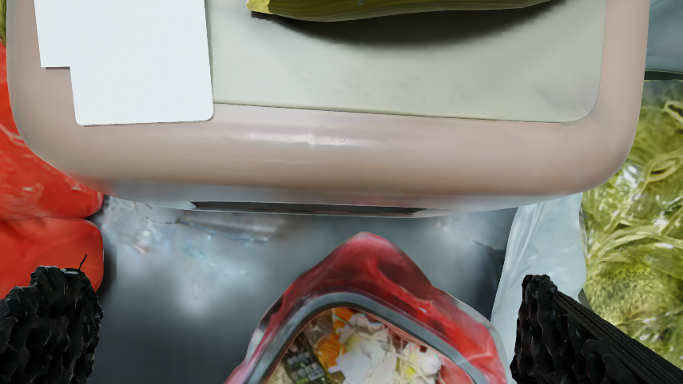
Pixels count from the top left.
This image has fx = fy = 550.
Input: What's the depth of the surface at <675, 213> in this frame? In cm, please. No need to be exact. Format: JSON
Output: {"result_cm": 66}
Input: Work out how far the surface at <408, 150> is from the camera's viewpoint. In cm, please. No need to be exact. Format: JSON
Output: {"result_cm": 23}
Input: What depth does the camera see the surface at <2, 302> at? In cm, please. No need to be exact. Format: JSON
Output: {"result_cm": 8}
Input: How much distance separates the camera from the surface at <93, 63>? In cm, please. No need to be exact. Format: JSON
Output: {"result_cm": 21}
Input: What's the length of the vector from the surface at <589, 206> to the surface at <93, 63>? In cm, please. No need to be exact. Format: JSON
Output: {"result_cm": 58}
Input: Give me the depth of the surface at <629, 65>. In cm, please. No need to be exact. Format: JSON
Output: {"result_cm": 24}
